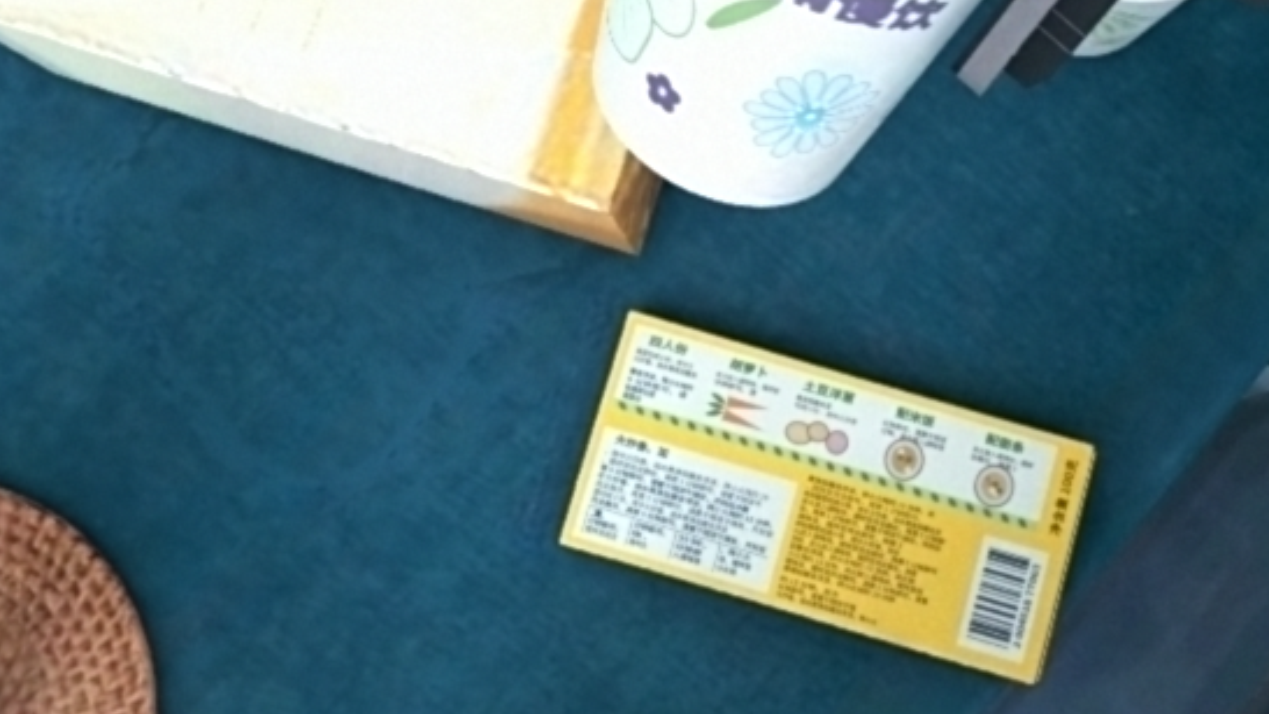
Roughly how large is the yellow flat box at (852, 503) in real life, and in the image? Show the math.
Real size ≈ 15.3 cm
Edge pixels: (593, 427), (1066, 566)
Size in the image = √((1066 - 593)² + (566 - 427)²) = 493 px
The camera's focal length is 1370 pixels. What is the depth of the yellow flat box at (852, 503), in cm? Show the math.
Distance = focal length · real size / size in the image = 1370 · 15.3 / 493 = 42.5 cm
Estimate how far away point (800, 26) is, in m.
0.209
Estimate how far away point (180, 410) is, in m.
0.445
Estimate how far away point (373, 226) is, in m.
0.456
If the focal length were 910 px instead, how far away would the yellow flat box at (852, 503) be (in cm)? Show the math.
Distance = focal length · real size / size in the image = 910 · 15.3 / 493 = 28.2 cm
